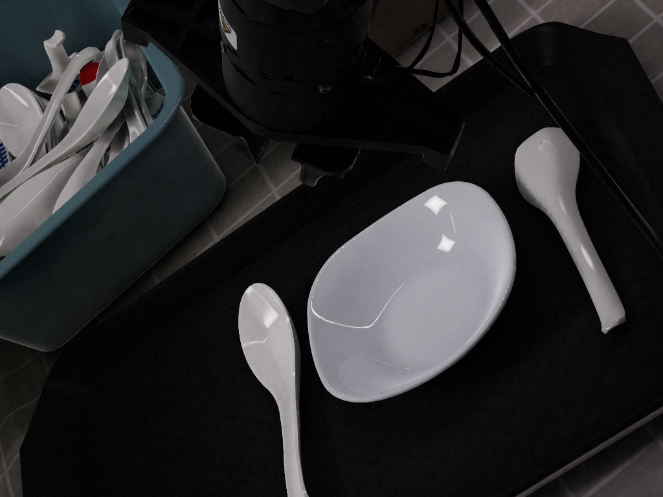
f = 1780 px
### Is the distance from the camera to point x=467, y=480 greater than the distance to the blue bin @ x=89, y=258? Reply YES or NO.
NO

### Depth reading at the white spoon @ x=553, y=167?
93.2cm

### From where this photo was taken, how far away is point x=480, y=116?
102.5cm

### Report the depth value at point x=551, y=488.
84.4cm

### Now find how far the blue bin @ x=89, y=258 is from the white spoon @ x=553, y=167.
32.3cm

